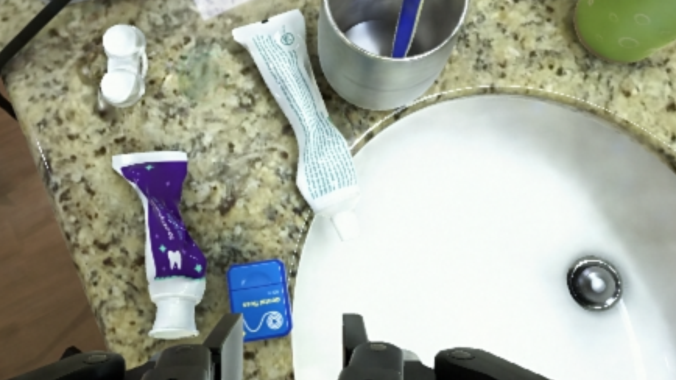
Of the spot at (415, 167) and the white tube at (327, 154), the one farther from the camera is the spot at (415, 167).
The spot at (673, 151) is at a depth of 0.364 meters.
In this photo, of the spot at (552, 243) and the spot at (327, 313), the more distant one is the spot at (552, 243).
